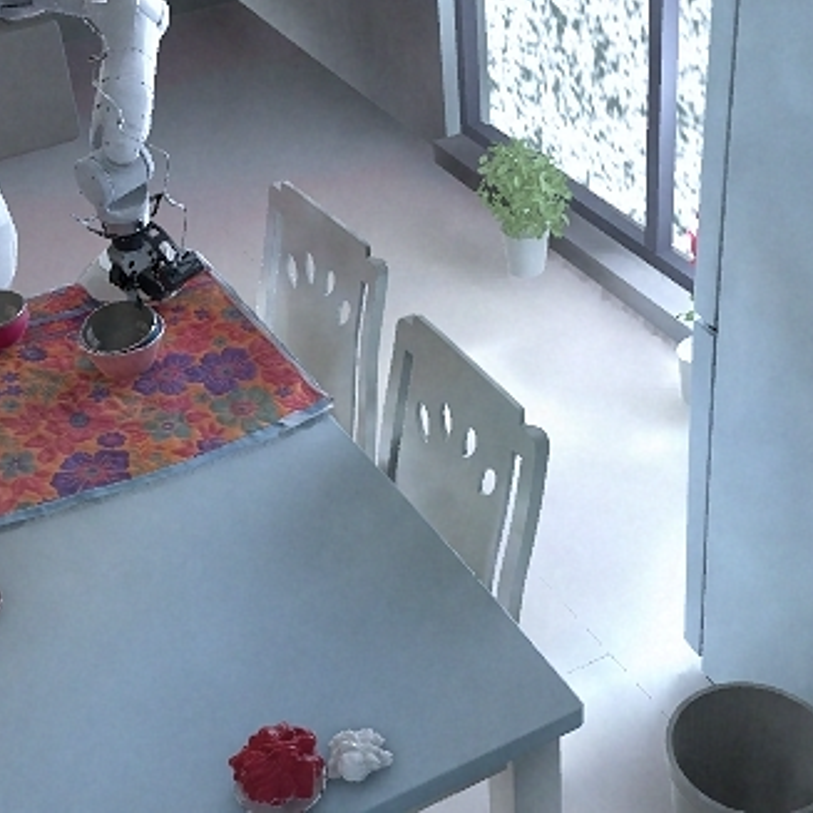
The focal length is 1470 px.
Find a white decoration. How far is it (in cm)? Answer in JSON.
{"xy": [349, 759], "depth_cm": 166.1}
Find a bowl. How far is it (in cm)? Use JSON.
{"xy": [118, 329], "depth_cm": 241.1}
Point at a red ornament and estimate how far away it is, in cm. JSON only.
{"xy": [269, 781], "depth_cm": 160.9}
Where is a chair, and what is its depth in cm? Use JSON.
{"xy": [431, 374], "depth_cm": 215.1}
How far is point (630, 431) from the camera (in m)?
3.40
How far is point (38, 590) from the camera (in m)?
1.97
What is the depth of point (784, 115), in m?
2.01
